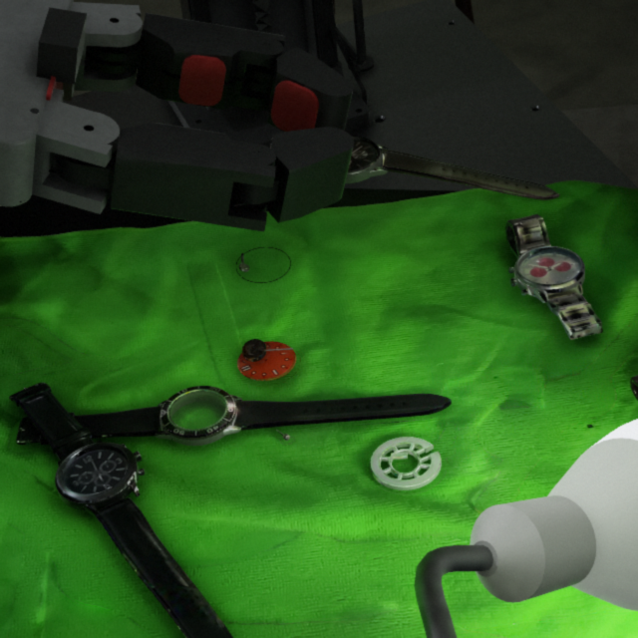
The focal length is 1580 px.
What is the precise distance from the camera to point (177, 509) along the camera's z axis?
830mm

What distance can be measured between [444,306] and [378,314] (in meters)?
0.039

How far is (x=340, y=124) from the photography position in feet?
3.180

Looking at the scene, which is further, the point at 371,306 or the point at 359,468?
the point at 371,306

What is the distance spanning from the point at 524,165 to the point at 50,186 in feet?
2.263

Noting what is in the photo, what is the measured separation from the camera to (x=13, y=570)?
0.807 m

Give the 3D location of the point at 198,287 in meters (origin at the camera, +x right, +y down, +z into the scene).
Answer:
(-0.074, -0.019, 0.975)

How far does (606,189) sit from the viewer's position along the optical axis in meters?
1.015

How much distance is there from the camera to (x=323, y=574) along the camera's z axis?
78.6 cm

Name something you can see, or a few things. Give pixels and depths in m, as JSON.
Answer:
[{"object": "white lamp", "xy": [595, 487], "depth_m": 0.633}, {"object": "small dark disc", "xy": [254, 348], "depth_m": 0.914}, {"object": "empty watch case", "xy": [194, 423], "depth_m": 0.865}, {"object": "red watch dial", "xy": [287, 359], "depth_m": 0.910}, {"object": "white plastic spacer ring", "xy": [379, 451], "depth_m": 0.844}, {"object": "black dial watch", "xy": [93, 465], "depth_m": 0.846}]

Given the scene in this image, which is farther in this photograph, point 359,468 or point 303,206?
point 303,206

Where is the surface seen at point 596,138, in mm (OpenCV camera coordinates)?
(393, -256, 2234)

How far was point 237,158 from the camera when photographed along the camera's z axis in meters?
0.882

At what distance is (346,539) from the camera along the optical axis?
0.802 m

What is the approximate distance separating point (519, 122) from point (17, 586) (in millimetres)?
881

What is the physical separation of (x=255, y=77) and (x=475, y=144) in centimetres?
56.5

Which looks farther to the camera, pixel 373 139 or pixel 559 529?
pixel 373 139

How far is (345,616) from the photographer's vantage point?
0.764m
